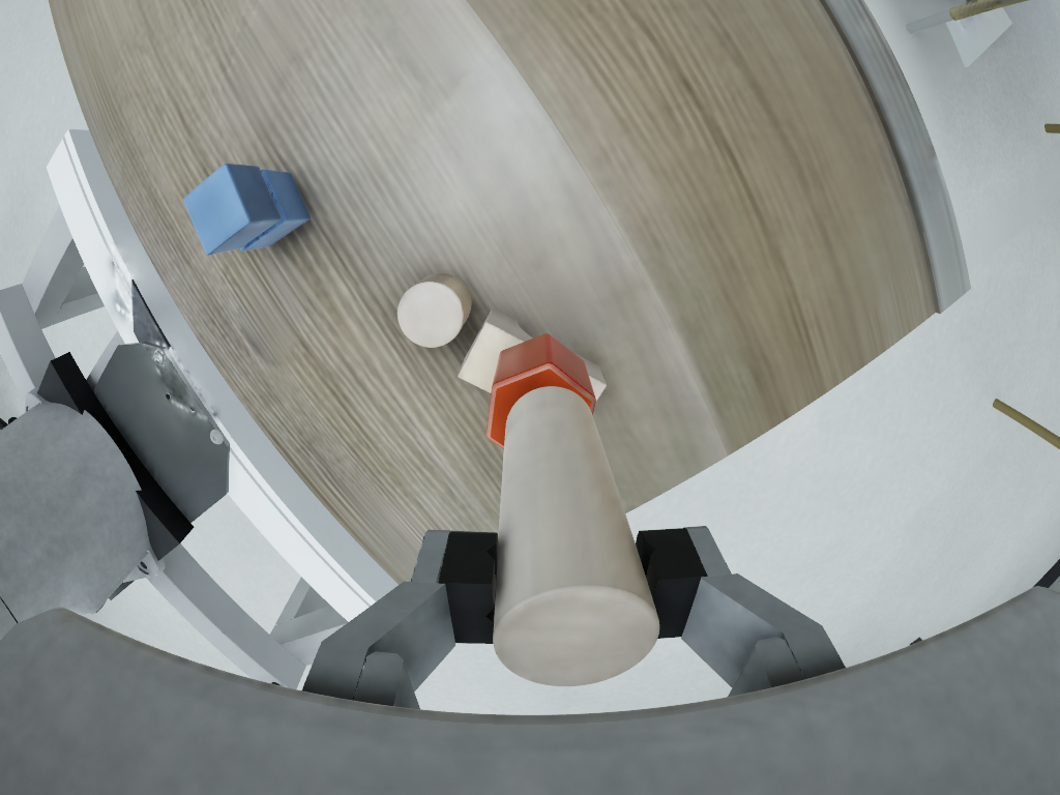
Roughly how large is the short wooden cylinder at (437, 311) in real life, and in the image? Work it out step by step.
Actual span ≈ 2.8 cm
Opposite edges: (412, 286), (458, 333)
Apparent span = sqrt((458 - 412)^2 + (333 - 286)^2) = 66 px
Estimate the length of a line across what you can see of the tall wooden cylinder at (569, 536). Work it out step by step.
Actual span ≈ 2.8 cm
Opposite edges: (498, 533), (634, 540)
Apparent span = sqrt((634 - 498)^2 + (540 - 533)^2) = 136 px
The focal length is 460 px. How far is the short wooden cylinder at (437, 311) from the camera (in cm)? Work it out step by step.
Distance from the camera = focal length * actual span / apparent span = 460 * 2.8 / 66 = 19.5 cm
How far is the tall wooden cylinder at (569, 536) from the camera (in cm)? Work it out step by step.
Distance from the camera = focal length * actual span / apparent span = 460 * 2.8 / 136 = 9.5 cm
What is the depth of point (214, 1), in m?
0.14
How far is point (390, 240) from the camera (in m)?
0.20
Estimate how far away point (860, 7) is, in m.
0.14
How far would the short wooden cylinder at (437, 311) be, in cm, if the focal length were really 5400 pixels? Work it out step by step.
Distance from the camera = focal length * actual span / apparent span = 5400 * 2.8 / 66 = 229.1 cm
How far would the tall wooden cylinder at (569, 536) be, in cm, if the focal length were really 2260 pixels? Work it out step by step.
Distance from the camera = focal length * actual span / apparent span = 2260 * 2.8 / 136 = 46.5 cm
